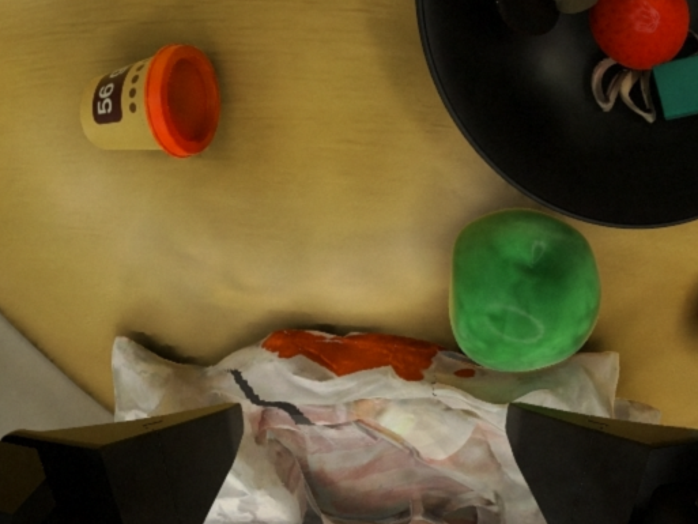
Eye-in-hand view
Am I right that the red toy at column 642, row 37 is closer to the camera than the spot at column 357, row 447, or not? Yes.
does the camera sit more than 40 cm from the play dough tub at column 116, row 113 No.
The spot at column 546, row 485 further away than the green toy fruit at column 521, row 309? No.
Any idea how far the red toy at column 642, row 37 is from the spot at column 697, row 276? 17.9 cm.
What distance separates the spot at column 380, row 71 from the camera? 21.2 cm.
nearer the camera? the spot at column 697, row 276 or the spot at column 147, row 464 The spot at column 147, row 464.
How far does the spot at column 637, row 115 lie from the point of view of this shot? 19.2 cm.
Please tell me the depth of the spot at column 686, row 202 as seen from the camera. 16.8 cm.
